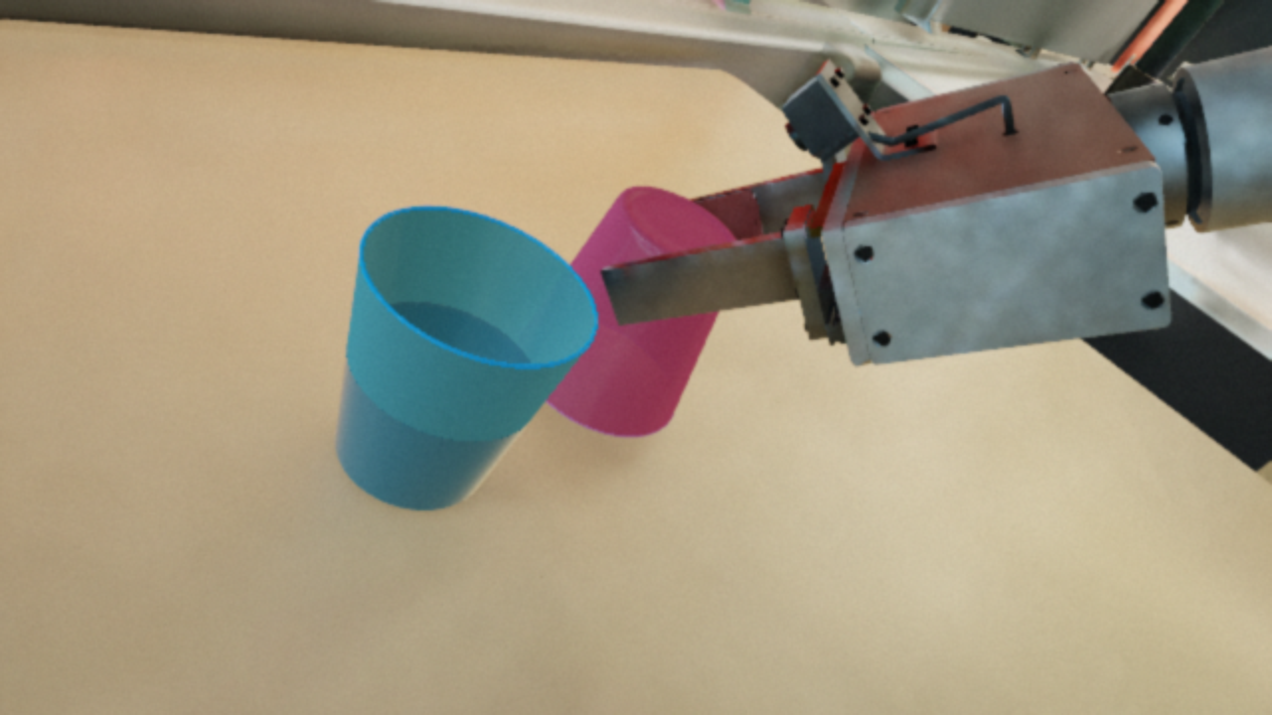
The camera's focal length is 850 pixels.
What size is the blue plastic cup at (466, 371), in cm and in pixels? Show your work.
True size ≈ 10.0 cm
Edge pixels: (448, 506), (488, 216)
Size in the image = √((488 − 448)² + (506 − 216)²) = 293 px
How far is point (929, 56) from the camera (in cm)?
127.4
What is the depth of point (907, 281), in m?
0.23
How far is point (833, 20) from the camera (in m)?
1.11
